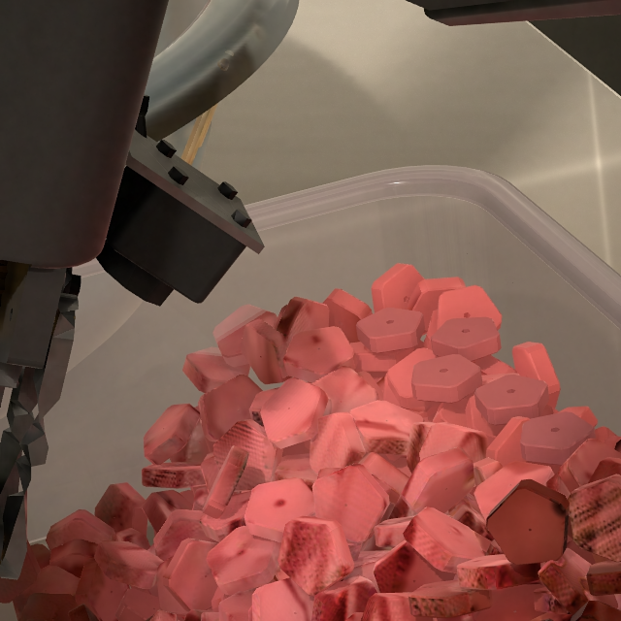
> Report the depth value at the pink hexagonal disc near (511, 401).
Estimated at 50.5 cm.
> Please determine how far apart pixel (539, 5) and the pink hexagonal disc near (511, 401) are.
That's roughly 23.8 cm.
> Tell me the distance from the viewpoint to pixel (110, 181).
42.3 cm, roughly.
> Is pixel (539, 5) nearer the camera than pixel (377, 311) is? (yes/no)
yes
> Compute the norm of the vector from pixel (297, 436) to pixel (110, 181).
Close to 12.2 cm.
> Okay, pixel (525, 515) versus pixel (297, 436): which one's closer to the camera?
Pixel (525, 515) is nearer the lens.
